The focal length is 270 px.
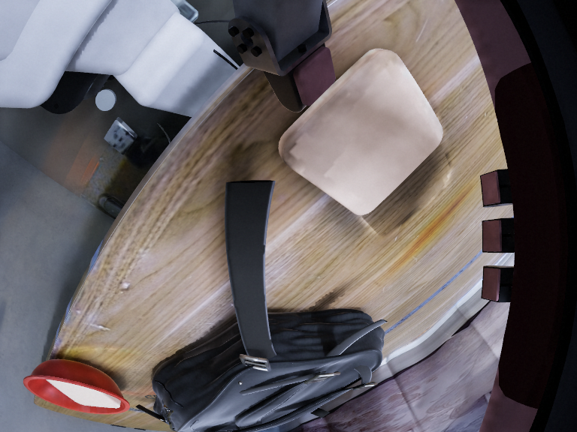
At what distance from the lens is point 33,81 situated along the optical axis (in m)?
0.20

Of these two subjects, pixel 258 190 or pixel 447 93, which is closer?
pixel 258 190

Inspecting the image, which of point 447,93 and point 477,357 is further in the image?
point 477,357

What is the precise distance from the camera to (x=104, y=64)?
346 mm

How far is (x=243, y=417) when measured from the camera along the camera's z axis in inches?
12.67

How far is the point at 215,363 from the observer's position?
9.39 inches

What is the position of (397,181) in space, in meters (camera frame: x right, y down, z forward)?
(0.088, -0.028, 0.205)

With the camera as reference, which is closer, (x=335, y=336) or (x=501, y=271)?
(x=501, y=271)

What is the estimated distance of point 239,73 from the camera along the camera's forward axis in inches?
5.69

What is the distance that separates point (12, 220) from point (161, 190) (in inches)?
37.15

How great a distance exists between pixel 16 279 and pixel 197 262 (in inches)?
31.38

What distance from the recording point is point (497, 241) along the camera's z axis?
158 mm

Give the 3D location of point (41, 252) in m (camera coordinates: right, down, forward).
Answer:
(-0.824, 0.122, 0.632)

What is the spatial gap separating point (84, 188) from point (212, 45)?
2.877ft

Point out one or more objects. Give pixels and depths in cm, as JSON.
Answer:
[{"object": "red bowl", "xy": [94, 382], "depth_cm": 23.1}, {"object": "black backpack", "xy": [313, 363], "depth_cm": 25.0}]

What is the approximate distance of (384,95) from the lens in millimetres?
156

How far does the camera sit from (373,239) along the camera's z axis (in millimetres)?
265

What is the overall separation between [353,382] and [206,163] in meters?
0.43
